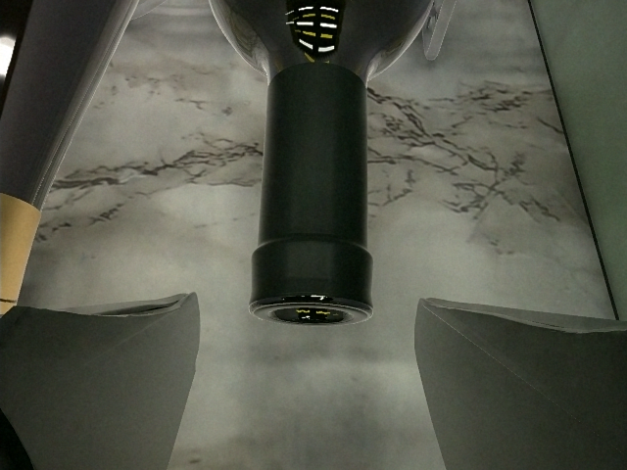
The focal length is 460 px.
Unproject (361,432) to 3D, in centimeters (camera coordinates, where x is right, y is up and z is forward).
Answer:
(1.4, -5.9, 13.8)

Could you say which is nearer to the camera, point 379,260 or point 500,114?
point 379,260

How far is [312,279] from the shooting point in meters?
0.097

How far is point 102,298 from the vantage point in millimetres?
151

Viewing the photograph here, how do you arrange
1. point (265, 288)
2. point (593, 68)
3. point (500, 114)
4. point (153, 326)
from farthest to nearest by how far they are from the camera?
point (500, 114)
point (593, 68)
point (265, 288)
point (153, 326)

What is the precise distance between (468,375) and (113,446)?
0.056 m

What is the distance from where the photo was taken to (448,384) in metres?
0.087

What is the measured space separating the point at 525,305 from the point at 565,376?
0.376 feet

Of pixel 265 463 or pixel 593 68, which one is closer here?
pixel 265 463

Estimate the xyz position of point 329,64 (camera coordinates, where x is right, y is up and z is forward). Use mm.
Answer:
(4, 44, 119)

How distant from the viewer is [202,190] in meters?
0.167

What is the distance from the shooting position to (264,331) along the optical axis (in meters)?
0.148

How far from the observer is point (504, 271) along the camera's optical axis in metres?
0.159

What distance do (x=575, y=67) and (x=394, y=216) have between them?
0.085m

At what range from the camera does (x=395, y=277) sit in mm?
156

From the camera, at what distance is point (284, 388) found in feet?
0.465
